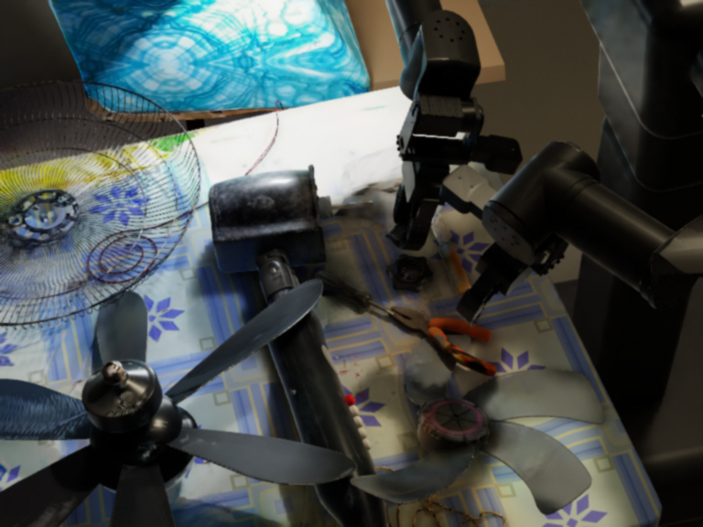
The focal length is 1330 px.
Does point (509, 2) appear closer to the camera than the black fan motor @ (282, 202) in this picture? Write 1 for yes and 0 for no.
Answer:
0
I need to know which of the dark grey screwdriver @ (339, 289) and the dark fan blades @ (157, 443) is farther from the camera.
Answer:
The dark grey screwdriver.
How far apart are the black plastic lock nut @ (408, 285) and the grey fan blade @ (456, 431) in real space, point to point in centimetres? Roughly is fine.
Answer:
29cm.
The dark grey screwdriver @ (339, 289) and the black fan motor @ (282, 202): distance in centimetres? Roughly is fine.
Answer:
15cm.
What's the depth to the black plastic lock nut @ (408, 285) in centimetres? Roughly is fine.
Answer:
196cm.
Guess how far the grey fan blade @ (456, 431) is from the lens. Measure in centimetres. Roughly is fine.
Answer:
174cm.
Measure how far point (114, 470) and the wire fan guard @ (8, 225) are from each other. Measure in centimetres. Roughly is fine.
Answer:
52cm.
